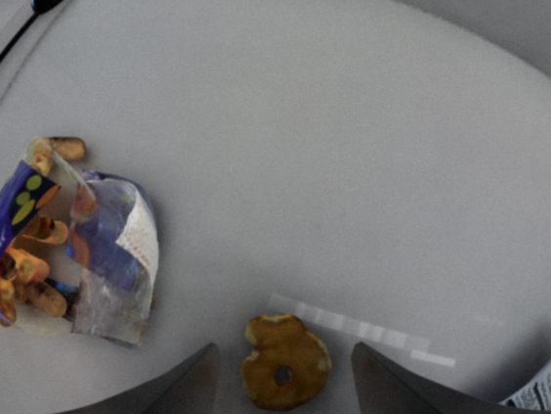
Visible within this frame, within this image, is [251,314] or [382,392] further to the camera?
[251,314]

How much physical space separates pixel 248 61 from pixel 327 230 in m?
0.102

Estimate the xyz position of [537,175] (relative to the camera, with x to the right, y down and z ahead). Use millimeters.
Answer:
(159, -20, 142)

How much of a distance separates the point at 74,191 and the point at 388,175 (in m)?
0.160

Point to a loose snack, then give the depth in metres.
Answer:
[310,358], 0.116 metres

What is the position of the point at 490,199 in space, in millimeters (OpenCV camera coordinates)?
(114, -5, 138)

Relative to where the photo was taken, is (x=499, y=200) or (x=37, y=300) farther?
(x=499, y=200)

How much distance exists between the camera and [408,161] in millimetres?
144

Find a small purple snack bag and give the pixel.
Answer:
[115, 262]

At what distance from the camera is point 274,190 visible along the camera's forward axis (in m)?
0.140

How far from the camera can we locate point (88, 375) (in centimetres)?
11.7

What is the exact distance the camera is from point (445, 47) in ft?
0.547

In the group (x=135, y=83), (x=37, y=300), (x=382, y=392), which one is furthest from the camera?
(x=135, y=83)

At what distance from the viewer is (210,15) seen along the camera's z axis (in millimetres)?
173

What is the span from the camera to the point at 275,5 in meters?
0.175

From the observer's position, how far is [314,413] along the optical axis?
11.3 centimetres

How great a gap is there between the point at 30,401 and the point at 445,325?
0.219 metres

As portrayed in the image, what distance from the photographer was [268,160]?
14.4 cm

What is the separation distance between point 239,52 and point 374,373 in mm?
168
